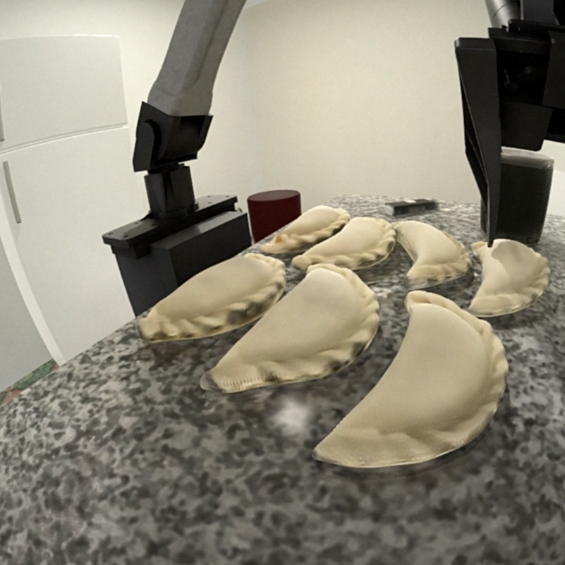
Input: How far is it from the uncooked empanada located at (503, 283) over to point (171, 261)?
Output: The distance from the uncooked empanada located at (503, 283) to point (171, 261) is 11.6 in.
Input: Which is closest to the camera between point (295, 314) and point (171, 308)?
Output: Comparing point (295, 314) with point (171, 308), the nearer to the camera is point (295, 314).
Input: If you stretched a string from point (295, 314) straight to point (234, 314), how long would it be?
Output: The estimated distance from point (234, 314) to point (295, 314) is 1.4 in.
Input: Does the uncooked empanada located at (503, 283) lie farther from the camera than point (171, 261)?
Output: No.
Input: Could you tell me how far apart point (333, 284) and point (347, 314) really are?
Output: The straight-line distance between point (333, 284) and point (347, 314) is 0.8 in.
